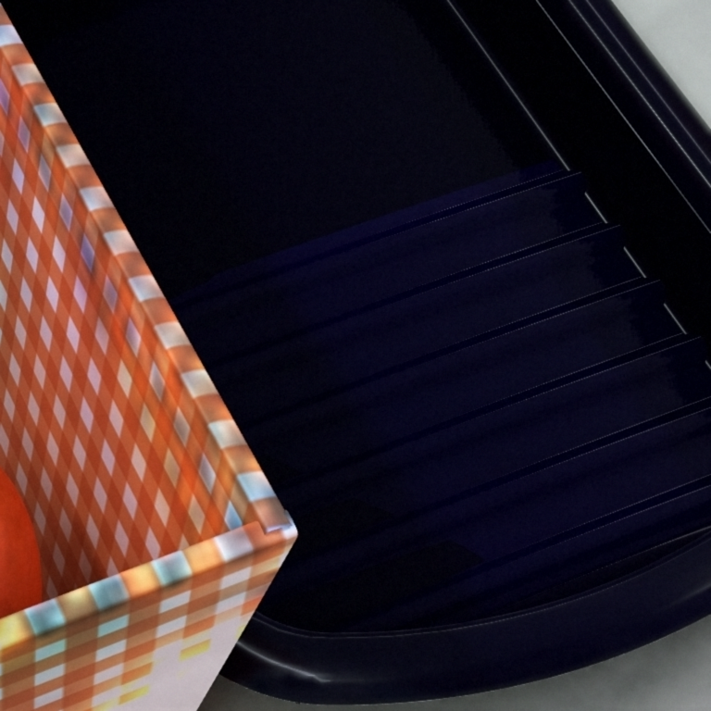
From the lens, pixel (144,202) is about 0.554 metres away.
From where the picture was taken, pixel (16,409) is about 0.476 metres away.
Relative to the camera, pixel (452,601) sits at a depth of 0.490 metres.
